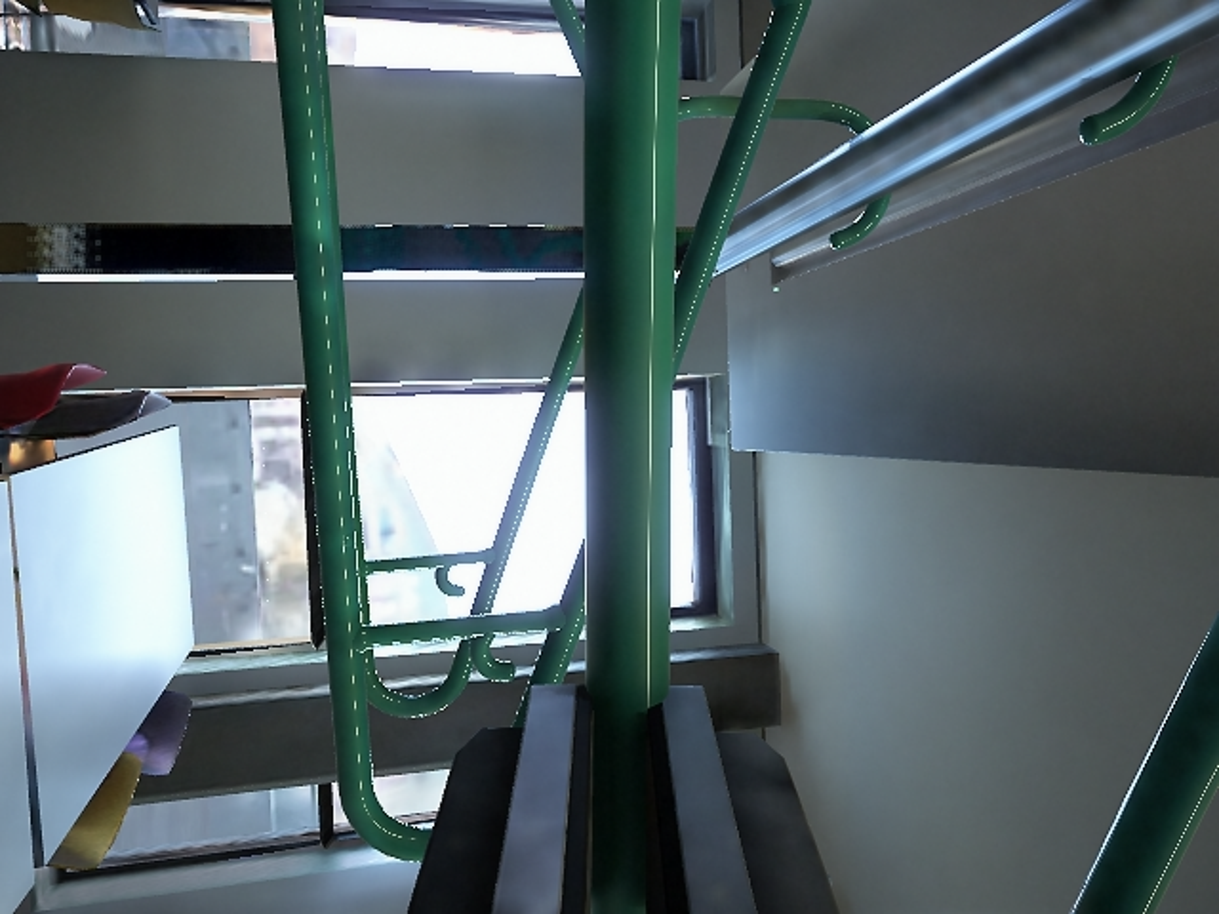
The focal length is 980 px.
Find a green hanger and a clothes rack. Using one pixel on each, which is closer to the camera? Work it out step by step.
Green hanger: at (353, 768), depth ≈ 24.0 cm
Clothes rack: at (829, 191), depth ≈ 39.3 cm
Compare the depths: 24.0 < 39.3
Answer: green hanger
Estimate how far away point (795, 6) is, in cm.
23.1
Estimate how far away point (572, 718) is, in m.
0.093
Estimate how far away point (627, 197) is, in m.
0.087
